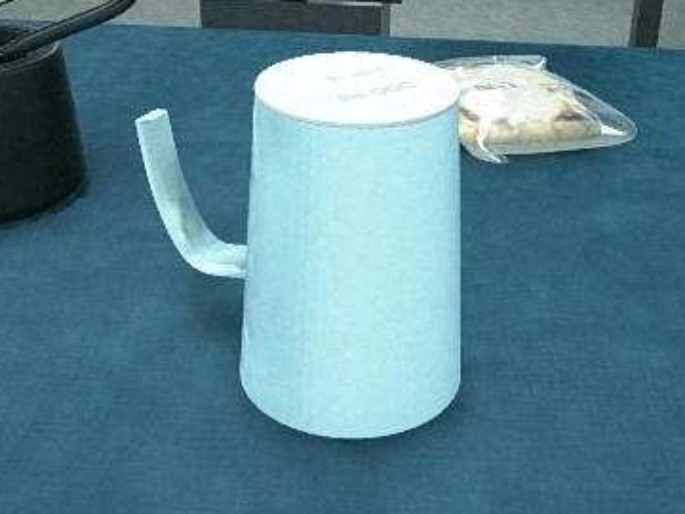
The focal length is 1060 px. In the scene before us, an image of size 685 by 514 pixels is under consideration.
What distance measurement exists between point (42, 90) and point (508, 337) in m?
0.224

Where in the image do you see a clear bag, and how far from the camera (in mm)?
[520,109], 541 mm

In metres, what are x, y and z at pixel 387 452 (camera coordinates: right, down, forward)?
(0.014, 0.060, 0.334)

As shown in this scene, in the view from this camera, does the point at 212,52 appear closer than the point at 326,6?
Yes

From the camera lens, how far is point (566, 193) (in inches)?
19.78

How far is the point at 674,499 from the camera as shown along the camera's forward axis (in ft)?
1.041

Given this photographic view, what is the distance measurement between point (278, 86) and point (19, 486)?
0.140 m

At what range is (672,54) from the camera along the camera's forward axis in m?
0.696

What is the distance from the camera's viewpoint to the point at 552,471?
328 mm

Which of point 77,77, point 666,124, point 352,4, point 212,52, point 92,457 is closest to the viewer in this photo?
point 92,457

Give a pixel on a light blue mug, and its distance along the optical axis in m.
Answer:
[387,143], 0.299 m

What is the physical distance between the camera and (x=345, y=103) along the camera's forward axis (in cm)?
30.6

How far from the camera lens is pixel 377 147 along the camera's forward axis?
29.9 cm

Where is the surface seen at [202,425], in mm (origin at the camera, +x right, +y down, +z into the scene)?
(-45, 53, 345)

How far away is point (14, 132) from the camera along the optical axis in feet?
1.472

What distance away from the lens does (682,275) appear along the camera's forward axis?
0.435 meters

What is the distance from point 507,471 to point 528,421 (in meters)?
0.026

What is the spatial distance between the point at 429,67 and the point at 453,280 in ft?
0.225
